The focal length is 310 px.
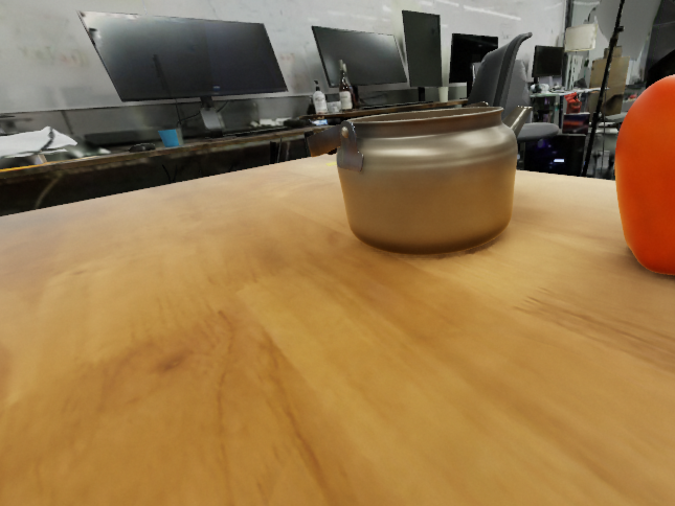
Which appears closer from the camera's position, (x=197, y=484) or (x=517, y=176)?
(x=197, y=484)

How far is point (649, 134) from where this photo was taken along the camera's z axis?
0.09 metres

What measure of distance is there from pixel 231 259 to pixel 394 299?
11.5 centimetres

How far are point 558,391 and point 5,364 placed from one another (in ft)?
0.67

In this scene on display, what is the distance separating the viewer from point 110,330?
16.8cm

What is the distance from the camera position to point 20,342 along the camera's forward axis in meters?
0.17

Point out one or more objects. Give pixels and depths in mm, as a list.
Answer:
- metal kettle (472, 164): 140 mm

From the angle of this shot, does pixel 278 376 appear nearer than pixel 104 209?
Yes

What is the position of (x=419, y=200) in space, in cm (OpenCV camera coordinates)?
(4.4, -2.7, 15.1)

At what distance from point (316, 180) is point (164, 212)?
0.15 meters

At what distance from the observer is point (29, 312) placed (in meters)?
0.20

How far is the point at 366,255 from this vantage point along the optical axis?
7.32 inches

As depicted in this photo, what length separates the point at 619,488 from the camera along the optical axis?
0.06 m

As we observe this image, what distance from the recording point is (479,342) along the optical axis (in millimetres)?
107

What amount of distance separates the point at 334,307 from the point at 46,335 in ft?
0.42

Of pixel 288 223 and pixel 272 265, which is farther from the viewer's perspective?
pixel 288 223

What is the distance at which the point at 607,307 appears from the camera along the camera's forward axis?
0.346 ft

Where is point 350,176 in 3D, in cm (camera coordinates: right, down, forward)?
(1.1, -4.4, 17.3)
